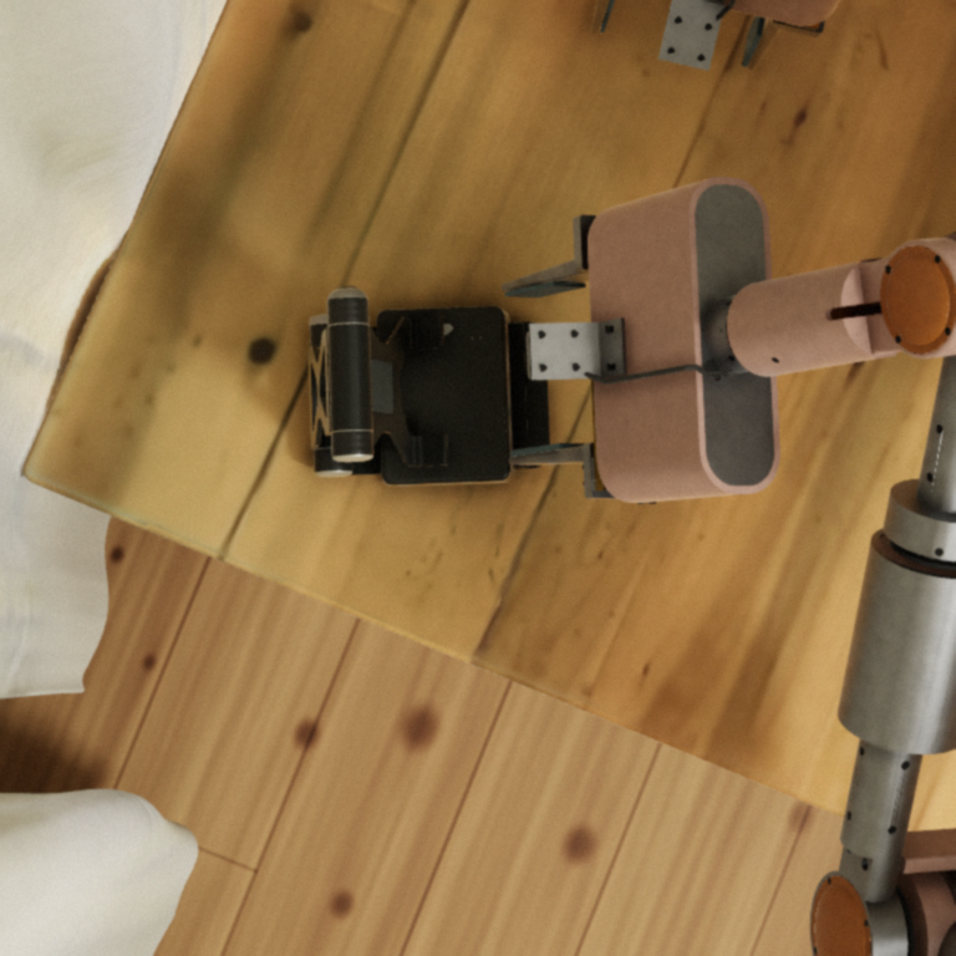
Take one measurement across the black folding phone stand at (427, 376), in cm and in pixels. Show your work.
True size ~ 9.7 cm
Opposite edges: (425, 308), (431, 485)
Apparent size = sqrt((431 - 425)**2 + (485 - 308)**2) = 177 px
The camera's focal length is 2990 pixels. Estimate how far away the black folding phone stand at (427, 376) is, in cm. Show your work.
Depth = focal length * true size / apparent size = 2990 * 9.7 / 177 = 163.9 cm
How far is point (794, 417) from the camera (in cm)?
165.3
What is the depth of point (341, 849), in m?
2.185
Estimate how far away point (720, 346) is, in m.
1.372
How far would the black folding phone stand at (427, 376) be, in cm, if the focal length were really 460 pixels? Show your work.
Depth = focal length * true size / apparent size = 460 * 9.7 / 177 = 25.2 cm
